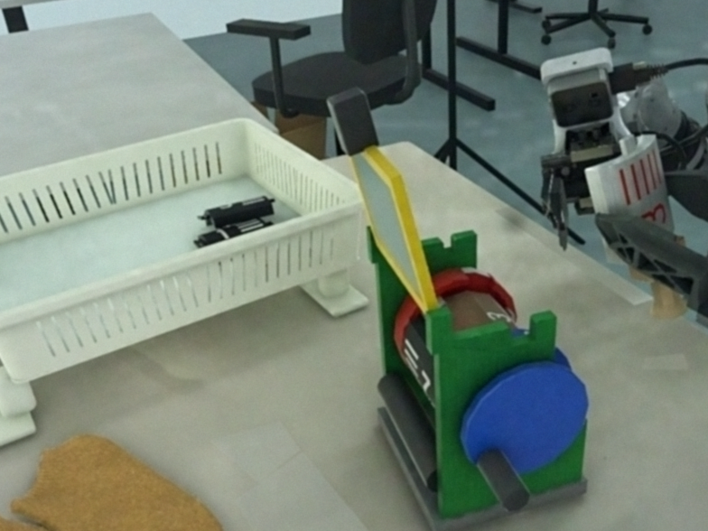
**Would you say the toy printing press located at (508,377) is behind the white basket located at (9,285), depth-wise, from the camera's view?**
No

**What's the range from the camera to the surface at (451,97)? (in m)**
2.239

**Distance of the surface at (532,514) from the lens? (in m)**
0.495

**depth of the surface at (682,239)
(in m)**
0.461

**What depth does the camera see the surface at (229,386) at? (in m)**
0.636

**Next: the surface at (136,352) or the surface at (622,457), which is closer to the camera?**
surface at (622,457)

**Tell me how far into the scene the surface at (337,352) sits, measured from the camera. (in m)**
0.666

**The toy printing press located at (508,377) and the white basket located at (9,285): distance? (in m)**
0.501

